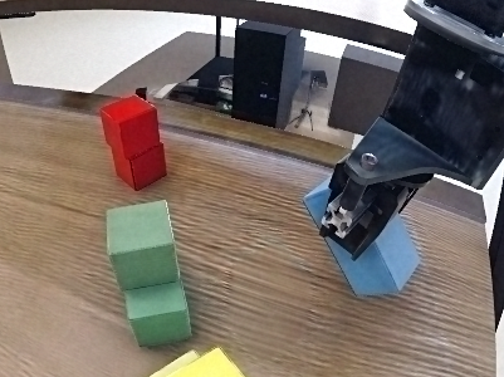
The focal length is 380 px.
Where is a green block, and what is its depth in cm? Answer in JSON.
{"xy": [130, 234], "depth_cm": 16.3}
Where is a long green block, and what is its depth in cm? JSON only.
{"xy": [158, 313], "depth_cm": 17.1}
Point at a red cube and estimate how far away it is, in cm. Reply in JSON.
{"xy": [122, 122], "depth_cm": 22.4}
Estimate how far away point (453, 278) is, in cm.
22.7
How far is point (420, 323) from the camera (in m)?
0.204
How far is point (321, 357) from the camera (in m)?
0.190
